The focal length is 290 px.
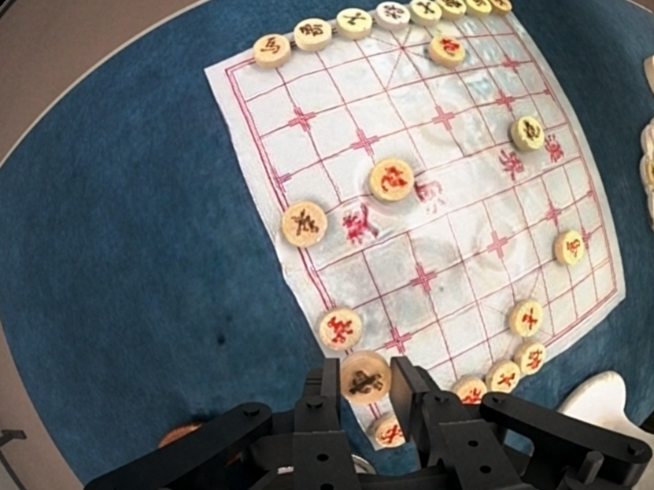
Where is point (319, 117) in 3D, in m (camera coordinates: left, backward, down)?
(0.005, -0.165, -0.078)

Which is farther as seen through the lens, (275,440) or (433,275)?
(433,275)

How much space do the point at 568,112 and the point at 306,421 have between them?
0.905 feet

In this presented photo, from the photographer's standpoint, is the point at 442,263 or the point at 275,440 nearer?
the point at 275,440

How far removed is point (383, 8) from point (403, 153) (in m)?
0.11

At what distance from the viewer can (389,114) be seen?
166 millimetres

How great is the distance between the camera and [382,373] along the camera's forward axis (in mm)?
116

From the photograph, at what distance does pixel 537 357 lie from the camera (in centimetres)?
15.4

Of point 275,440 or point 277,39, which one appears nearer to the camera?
point 275,440

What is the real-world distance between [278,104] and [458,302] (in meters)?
0.17

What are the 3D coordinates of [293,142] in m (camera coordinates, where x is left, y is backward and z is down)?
(0.020, -0.166, -0.062)

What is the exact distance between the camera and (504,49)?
164 millimetres

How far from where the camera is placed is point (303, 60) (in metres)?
0.17

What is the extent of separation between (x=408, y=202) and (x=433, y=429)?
0.13 m

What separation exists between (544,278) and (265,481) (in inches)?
8.05

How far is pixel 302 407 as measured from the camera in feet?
0.25

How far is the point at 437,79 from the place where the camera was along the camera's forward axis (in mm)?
164

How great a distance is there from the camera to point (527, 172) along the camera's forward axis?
16.4 cm

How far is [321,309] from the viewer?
167mm

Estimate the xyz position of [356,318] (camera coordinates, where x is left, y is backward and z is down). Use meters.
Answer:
(-0.017, -0.156, 0.041)

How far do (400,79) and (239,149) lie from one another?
0.370 feet
